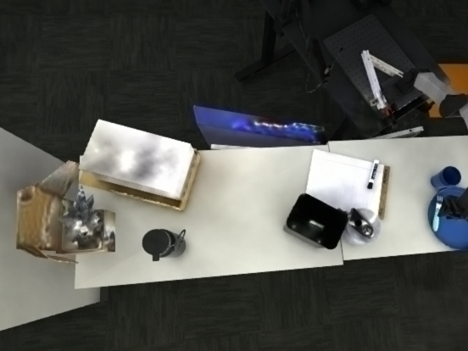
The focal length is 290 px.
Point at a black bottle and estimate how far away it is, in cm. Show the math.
Position in the image: (161, 248)
Edge pixels: (164, 228), (164, 257)
Apparent size = 257 - 228 = 29 px
True size: about 8.2 cm
Distance = focal length * true size / apparent size = 290 * 8.2 / 29 = 82.0 cm
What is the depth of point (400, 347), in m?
2.041
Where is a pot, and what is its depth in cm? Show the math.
Position in the image: (360, 231)
Edge pixels: (356, 208), (369, 244)
Apparent size = sqrt((369 - 356)^2 + (244 - 208)^2) = 38 px
True size: about 12.9 cm
Distance = focal length * true size / apparent size = 290 * 12.9 / 38 = 98.4 cm
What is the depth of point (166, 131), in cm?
217.5
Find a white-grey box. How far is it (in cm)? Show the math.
Position in the image: (158, 166)
Edge pixels: (130, 187), (145, 131)
Apparent size = sqrt((145 - 130)^2 + (187 - 131)^2) = 58 px
True size: about 19.2 cm
Distance = focal length * true size / apparent size = 290 * 19.2 / 58 = 96.0 cm
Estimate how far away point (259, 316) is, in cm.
198.9
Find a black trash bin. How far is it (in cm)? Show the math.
Position in the image: (320, 228)
Edge pixels: (290, 210), (341, 235)
Apparent size = sqrt((341 - 290)^2 + (235 - 210)^2) = 57 px
True size: about 17.7 cm
Distance = focal length * true size / apparent size = 290 * 17.7 / 57 = 90.1 cm
